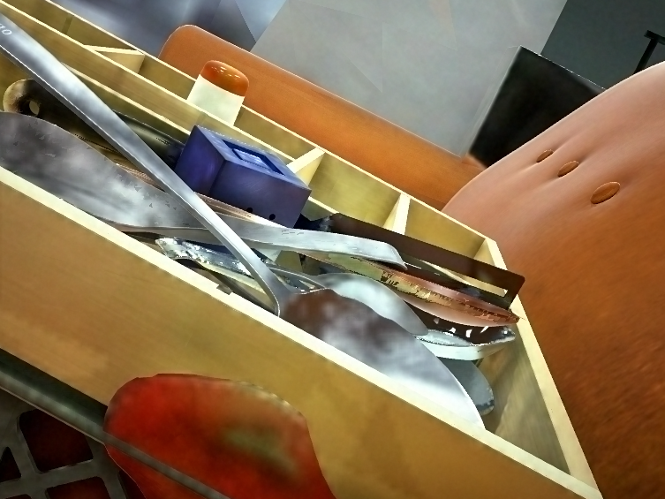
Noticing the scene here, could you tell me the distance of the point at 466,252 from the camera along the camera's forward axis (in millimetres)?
458

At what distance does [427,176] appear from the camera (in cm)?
114.0

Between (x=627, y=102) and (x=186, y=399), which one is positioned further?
(x=627, y=102)

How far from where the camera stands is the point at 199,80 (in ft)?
1.345

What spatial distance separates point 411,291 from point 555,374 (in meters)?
0.118

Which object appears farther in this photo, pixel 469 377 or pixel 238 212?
pixel 469 377

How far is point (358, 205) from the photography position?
0.461 m

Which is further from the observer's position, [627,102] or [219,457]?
[627,102]

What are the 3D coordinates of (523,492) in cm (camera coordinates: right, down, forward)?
(4.7, 6.0, 17.4)

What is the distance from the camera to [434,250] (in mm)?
295

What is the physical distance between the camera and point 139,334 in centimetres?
17.8

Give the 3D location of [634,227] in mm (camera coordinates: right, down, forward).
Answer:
(180, -13, 417)

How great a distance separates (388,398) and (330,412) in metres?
0.015

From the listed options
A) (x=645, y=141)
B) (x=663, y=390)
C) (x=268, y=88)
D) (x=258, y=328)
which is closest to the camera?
(x=258, y=328)

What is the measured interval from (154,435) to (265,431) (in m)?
0.030

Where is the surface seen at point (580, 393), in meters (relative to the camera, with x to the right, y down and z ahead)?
(0.108, 0.062, 0.304)

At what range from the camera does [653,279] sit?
353 mm

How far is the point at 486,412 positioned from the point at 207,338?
0.411 feet

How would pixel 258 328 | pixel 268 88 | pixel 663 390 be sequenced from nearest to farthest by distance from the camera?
pixel 258 328
pixel 663 390
pixel 268 88

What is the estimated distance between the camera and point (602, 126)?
29.57 inches

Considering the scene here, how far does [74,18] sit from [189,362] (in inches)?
14.03

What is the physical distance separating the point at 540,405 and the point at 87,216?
148 mm

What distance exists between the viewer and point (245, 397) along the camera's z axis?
178 millimetres
